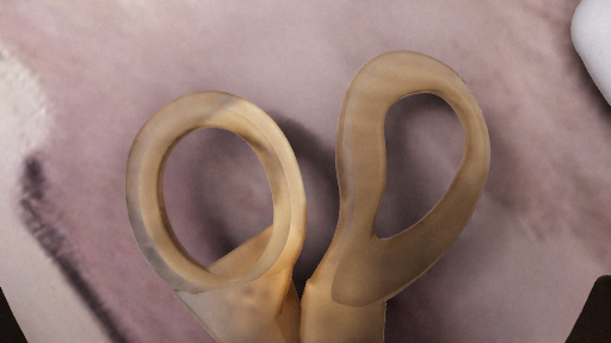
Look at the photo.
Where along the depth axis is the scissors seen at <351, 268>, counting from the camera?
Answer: Depth: 5.9 inches.
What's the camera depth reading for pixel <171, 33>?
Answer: 7.1 inches or so.
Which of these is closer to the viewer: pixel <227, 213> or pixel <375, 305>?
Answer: Pixel <375, 305>, it seems.
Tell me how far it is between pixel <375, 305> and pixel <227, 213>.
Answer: Just about 2.2 inches.
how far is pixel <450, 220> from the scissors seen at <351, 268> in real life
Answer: Around 1.0 inches.
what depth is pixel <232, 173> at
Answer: Roughly 7.2 inches from the viewpoint.
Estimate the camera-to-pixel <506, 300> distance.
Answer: Roughly 7.6 inches from the viewpoint.
